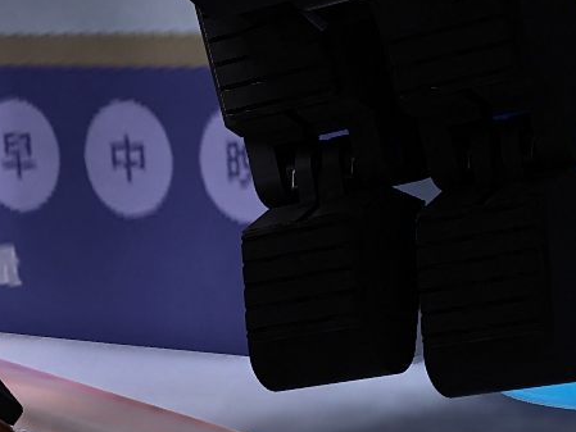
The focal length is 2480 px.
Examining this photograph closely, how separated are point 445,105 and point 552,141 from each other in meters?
0.018

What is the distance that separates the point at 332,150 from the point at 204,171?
3.11 inches

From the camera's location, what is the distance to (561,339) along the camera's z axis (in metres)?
0.359

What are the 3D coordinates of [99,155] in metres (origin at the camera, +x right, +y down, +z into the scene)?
(-0.036, -0.012, 0.478)

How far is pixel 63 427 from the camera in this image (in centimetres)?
37.9

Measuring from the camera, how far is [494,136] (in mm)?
377

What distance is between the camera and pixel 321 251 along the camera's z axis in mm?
377

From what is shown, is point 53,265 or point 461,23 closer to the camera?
point 461,23

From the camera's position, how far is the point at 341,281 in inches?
14.74

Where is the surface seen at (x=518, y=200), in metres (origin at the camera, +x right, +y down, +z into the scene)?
(0.034, -0.002, 0.362)

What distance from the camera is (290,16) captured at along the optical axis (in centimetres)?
30.2

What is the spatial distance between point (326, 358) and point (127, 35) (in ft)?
0.372

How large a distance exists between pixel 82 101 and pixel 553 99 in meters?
0.136

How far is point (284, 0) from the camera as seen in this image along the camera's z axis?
0.290 metres

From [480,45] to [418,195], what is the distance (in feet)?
0.300

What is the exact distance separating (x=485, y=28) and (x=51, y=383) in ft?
0.319

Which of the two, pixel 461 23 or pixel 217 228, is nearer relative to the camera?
pixel 461 23

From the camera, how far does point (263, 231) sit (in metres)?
0.384

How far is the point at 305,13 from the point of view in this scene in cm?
30.2

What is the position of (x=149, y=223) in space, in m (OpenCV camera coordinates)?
(-0.027, 0.001, 0.473)

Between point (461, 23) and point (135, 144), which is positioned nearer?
point (461, 23)
